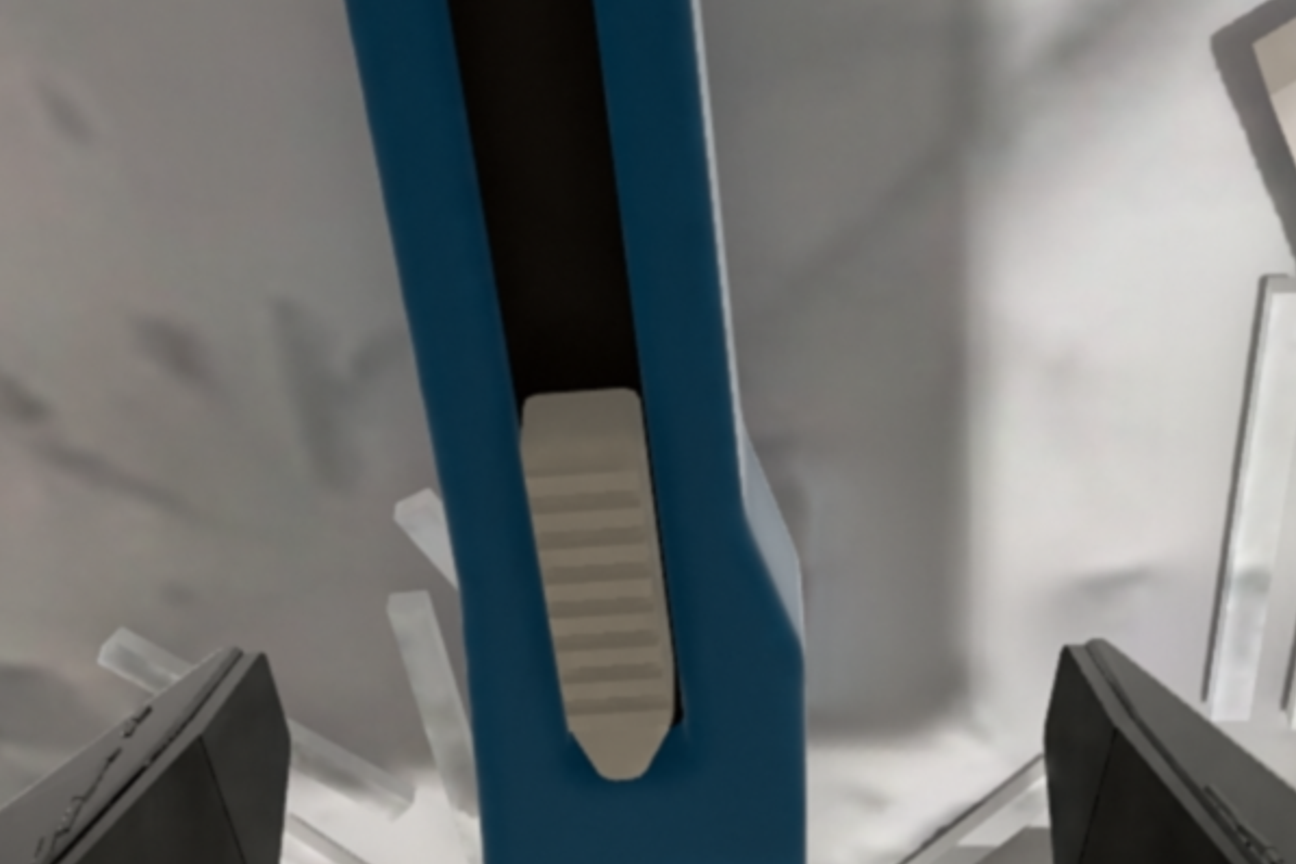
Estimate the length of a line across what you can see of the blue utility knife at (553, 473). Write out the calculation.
Actual span ~ 2.2 cm
Endpoints: (438, 492), (748, 442)
Span in pixels = sqrt((748 - 438)**2 + (492 - 442)**2) = 314 px
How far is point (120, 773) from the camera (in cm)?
11.8
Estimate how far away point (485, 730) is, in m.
0.17
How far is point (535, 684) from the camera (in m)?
0.17
